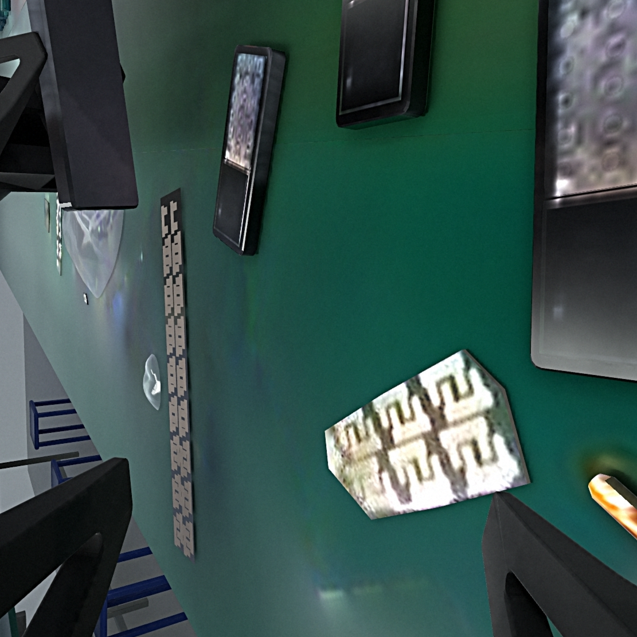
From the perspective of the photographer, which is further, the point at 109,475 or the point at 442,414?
the point at 442,414

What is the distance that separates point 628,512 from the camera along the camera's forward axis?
0.167 metres

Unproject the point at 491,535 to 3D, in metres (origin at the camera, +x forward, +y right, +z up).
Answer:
(0.108, 0.033, -0.042)

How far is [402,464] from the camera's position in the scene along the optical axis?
0.259 meters

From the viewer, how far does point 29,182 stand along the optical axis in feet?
1.201

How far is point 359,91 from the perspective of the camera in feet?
0.854

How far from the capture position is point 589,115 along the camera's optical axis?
0.170 meters

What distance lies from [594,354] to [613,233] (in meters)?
0.036

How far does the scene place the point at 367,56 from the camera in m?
0.255

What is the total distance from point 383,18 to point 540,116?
0.098m

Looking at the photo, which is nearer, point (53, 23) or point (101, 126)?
point (53, 23)

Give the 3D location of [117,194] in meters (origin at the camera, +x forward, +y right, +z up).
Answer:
(0.338, -0.120, 0.074)

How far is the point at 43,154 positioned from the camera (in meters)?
0.367

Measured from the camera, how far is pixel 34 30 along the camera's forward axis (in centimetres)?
29.7

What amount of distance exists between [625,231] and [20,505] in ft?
0.529

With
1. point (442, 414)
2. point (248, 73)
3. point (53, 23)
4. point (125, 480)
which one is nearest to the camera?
point (125, 480)

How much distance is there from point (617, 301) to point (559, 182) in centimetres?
4.1
